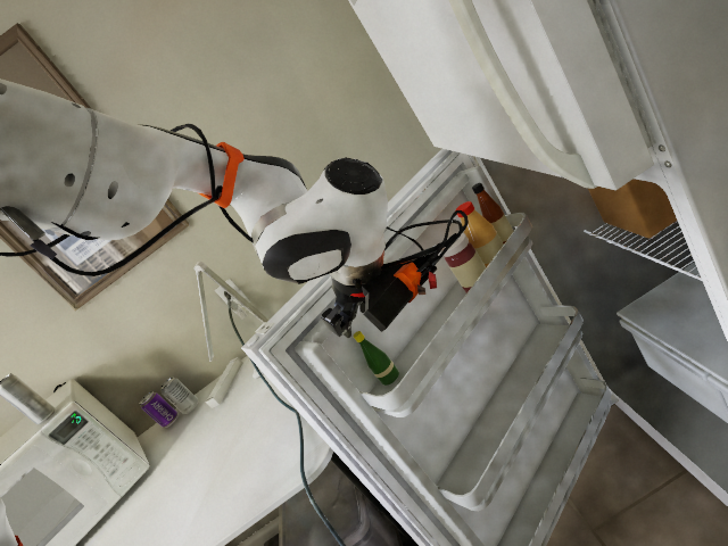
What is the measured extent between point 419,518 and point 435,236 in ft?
2.020

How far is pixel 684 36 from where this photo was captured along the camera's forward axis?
478mm

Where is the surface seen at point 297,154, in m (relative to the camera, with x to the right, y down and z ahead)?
(-0.217, -0.387, 1.540)

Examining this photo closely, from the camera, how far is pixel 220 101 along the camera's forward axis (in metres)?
1.457

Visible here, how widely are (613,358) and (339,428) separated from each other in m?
0.963

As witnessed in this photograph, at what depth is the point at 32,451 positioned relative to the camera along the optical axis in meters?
1.229

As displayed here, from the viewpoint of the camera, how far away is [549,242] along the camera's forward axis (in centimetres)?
128.1

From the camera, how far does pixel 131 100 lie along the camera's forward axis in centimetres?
141.4

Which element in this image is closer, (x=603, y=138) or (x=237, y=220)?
(x=603, y=138)

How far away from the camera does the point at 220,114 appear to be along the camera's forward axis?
4.812 ft

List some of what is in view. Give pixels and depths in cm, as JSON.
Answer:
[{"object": "violet can", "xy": [164, 416], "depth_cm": 158.2}, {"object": "green bottle", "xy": [383, 369], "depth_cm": 92.8}, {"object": "silver can", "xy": [13, 396], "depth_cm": 126.4}, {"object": "white power strip", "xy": [221, 390], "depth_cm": 151.8}, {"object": "folding desk lamp", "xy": [263, 319], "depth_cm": 145.2}]

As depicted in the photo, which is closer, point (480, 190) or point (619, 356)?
point (480, 190)

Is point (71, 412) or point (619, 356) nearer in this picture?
point (71, 412)

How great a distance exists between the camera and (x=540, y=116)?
56.9 centimetres

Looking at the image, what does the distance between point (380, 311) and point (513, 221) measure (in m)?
0.591

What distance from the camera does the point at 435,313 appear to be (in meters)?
1.064

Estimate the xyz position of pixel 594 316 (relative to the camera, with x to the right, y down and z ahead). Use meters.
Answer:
(0.670, 0.127, 1.376)

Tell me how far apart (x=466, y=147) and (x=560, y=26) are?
0.478 m
